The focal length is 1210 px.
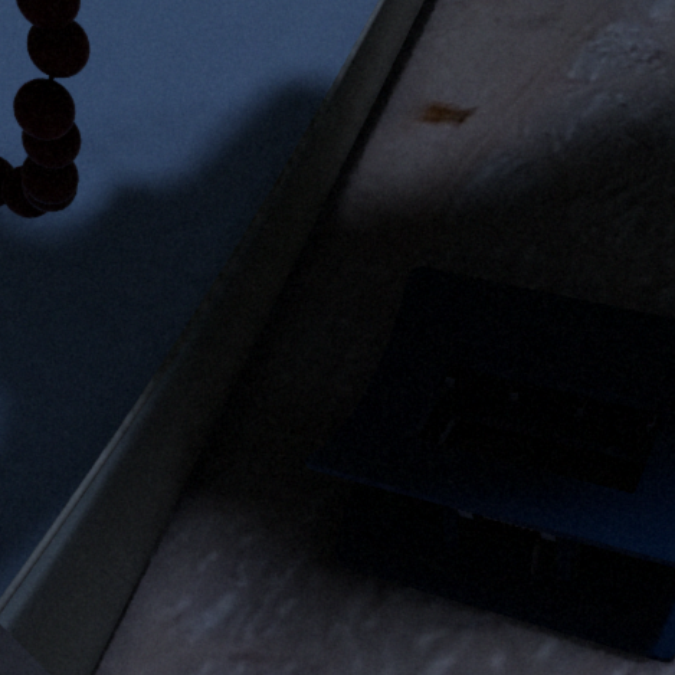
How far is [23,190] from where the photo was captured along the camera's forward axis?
229 mm

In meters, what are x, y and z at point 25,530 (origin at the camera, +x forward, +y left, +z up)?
(0.238, 0.061, -0.038)

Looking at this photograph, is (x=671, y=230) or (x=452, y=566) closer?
(x=452, y=566)

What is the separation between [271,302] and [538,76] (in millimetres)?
98

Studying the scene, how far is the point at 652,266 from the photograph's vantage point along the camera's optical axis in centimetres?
26.1

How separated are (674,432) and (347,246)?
10.4 cm

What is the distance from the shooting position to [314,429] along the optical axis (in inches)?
9.71

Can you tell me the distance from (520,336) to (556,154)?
0.089 metres

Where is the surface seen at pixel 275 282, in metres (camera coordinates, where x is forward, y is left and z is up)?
(0.267, 0.013, 0.011)

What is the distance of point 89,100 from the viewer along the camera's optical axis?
333 mm

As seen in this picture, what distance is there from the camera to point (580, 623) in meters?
0.202

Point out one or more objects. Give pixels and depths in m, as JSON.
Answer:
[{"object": "red bead bracelet", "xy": [46, 161], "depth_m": 0.214}]

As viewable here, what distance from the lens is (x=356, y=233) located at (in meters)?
0.285

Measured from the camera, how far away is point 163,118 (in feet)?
1.057

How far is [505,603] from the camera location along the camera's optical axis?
20.8 centimetres

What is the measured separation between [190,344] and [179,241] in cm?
6.9
